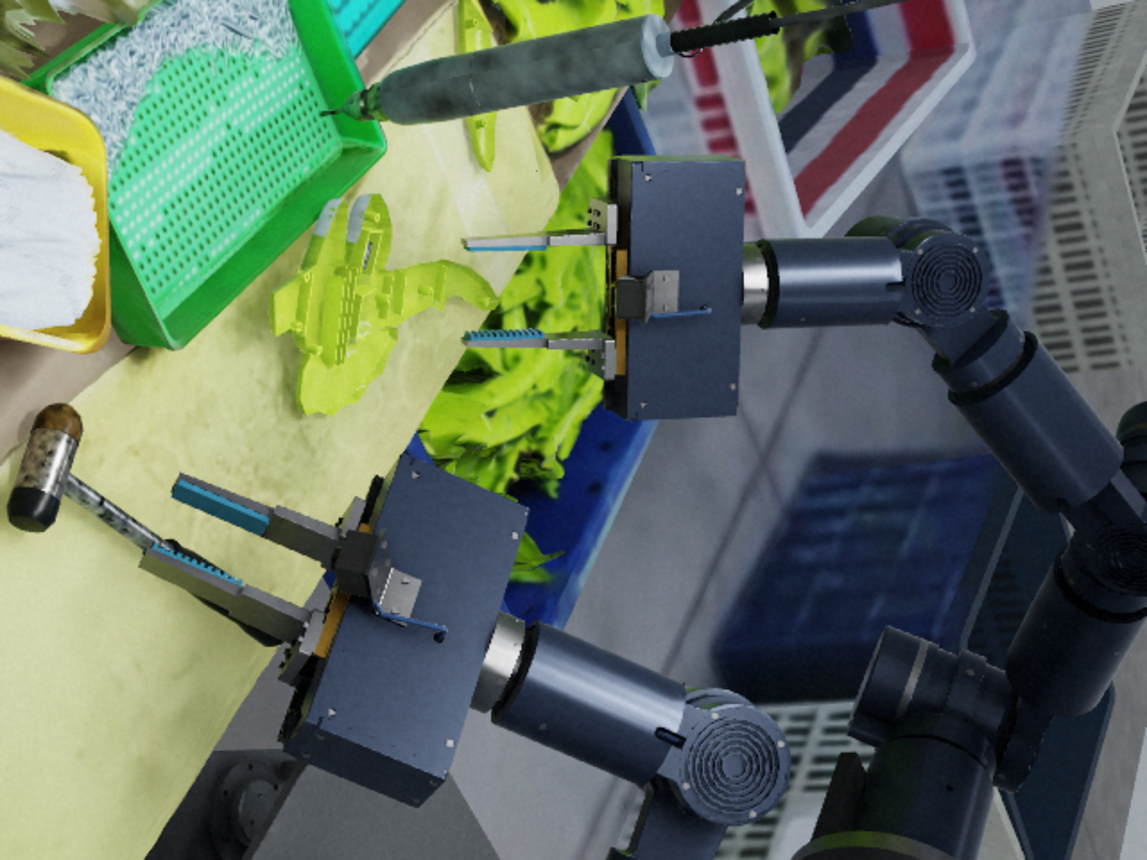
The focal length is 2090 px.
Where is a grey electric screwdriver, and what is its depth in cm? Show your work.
Position in the image: (615, 49)
Opposite edges: (543, 35), (556, 99)
Size in pixels = √((556 - 543)² + (99 - 35)²) = 65 px
Physical size ≈ 3.3 cm
Depth = focal length × physical size / size in pixels = 2090 × 3.3 / 65 = 106.1 cm
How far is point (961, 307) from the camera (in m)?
1.351
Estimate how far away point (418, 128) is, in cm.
132.8
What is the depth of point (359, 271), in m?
1.201
